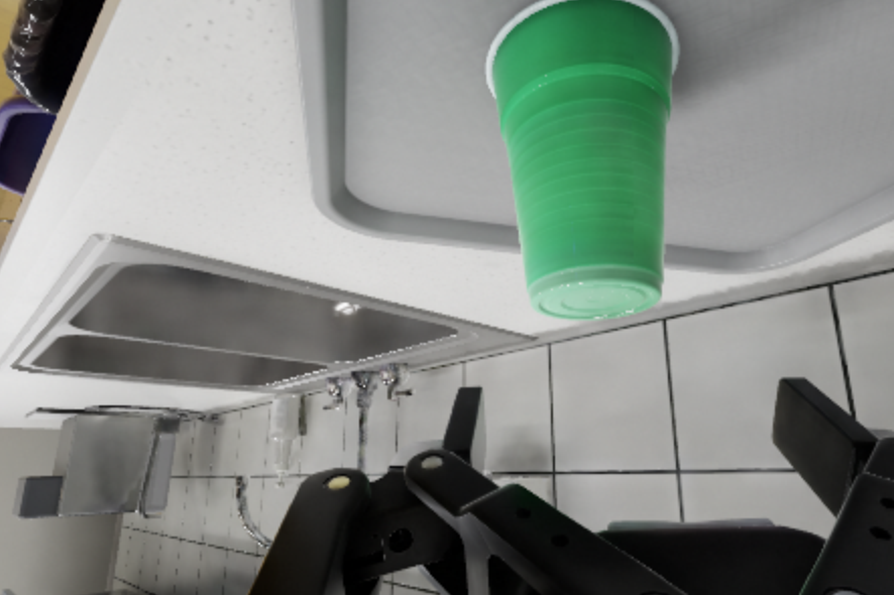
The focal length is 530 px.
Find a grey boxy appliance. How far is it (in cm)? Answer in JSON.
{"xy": [91, 446], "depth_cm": 157.7}
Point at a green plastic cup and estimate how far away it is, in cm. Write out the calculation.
Pixel: (610, 83)
Endpoints: (508, 154), (665, 154)
Size in the image = 665 − 508 = 157 px
True size ≈ 6.8 cm
Depth = focal length × true size / size in the image = 530 × 6.8 / 157 = 23.0 cm
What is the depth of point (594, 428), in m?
0.771
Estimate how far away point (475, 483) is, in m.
0.104
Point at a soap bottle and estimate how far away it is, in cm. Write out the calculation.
Pixel: (281, 434)
Endpoints: (279, 487), (287, 393)
Size in the image = √((287 − 279)² + (487 − 393)²) = 94 px
True size ≈ 22.8 cm
Depth = focal length × true size / size in the image = 530 × 22.8 / 94 = 128.6 cm
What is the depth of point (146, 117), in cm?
29.4
